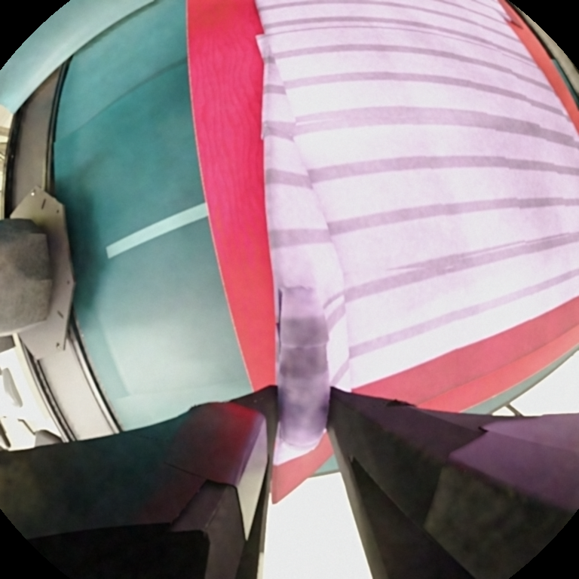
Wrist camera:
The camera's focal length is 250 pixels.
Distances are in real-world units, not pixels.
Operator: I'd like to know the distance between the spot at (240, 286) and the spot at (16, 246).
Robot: About 24.4 cm
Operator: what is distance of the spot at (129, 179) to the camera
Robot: About 19.9 cm
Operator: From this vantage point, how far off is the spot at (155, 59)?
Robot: About 17.9 cm
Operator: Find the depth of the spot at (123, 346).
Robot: About 22.1 cm
